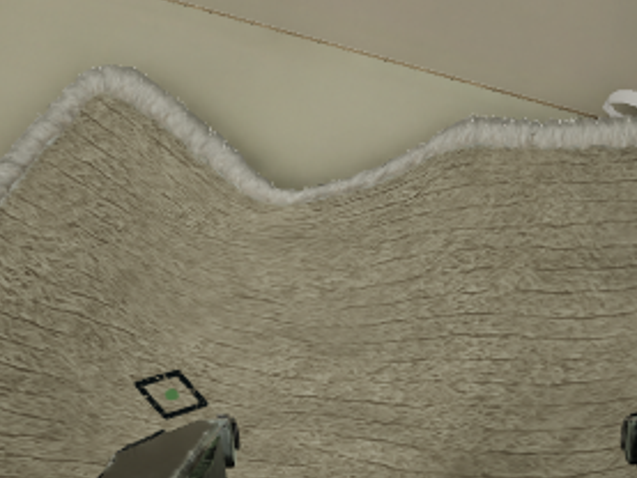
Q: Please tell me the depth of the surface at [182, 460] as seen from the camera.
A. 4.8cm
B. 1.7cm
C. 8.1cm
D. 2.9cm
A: C. 8.1cm
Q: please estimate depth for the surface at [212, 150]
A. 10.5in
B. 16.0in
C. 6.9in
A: A. 10.5in
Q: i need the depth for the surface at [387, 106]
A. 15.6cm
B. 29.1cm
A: B. 29.1cm
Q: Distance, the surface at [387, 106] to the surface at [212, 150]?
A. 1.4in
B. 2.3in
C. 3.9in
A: B. 2.3in
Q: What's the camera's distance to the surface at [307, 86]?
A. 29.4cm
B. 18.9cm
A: A. 29.4cm
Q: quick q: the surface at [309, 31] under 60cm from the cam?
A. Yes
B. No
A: A. Yes
